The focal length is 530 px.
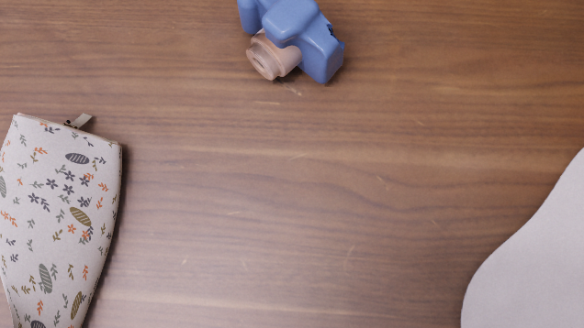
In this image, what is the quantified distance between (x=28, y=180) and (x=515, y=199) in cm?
32.1

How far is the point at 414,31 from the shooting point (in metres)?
0.411

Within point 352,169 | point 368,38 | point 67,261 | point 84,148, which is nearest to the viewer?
point 67,261

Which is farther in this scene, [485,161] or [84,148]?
[485,161]

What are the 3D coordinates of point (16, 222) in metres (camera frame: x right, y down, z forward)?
(-0.166, 0.035, 0.321)

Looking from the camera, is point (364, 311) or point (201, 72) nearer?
point (364, 311)

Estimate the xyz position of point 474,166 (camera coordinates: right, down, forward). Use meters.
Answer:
(0.129, 0.002, 0.379)

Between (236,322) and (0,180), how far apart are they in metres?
0.172

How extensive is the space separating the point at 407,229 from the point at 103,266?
0.205 metres

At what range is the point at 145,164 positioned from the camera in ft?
1.247

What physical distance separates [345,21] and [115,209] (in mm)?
220

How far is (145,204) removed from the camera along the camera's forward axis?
37.2cm

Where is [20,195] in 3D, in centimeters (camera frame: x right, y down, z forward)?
(-16.6, 1.9, 32.6)

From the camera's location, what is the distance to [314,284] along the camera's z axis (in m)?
0.355

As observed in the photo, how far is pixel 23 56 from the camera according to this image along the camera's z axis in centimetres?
40.5

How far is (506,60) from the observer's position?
40.3 centimetres

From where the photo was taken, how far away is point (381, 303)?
352mm

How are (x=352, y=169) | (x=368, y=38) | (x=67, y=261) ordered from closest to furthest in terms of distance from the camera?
(x=67, y=261), (x=352, y=169), (x=368, y=38)

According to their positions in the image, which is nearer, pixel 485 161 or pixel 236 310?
pixel 236 310

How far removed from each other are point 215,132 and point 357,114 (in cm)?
10.4

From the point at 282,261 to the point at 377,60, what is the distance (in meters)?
0.166

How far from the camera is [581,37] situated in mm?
409

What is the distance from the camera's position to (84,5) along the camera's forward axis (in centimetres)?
41.8
